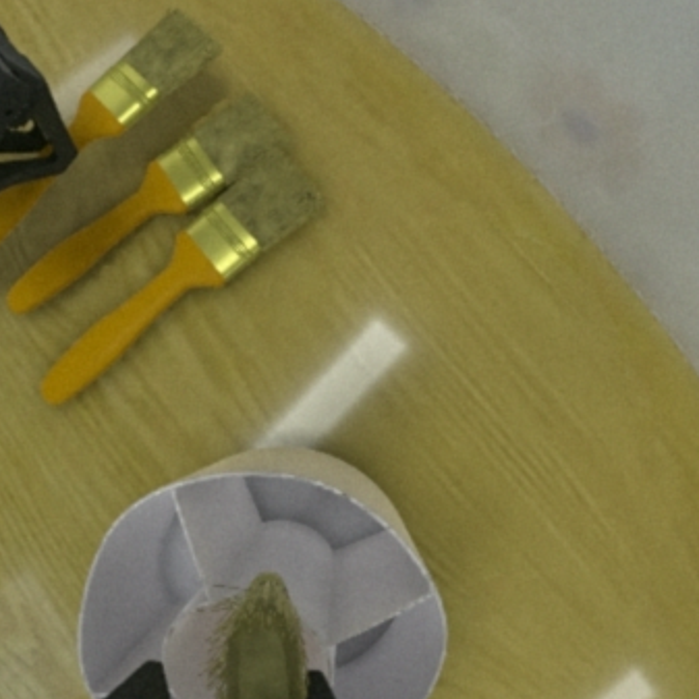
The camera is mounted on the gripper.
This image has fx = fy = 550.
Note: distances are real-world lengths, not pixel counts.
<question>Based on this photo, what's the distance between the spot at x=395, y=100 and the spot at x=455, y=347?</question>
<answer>140 millimetres</answer>
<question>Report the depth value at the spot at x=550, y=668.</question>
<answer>252 millimetres</answer>
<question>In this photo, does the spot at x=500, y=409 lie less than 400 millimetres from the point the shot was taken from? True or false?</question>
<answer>True</answer>
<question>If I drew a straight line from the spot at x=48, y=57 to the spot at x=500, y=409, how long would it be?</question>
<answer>351 millimetres</answer>
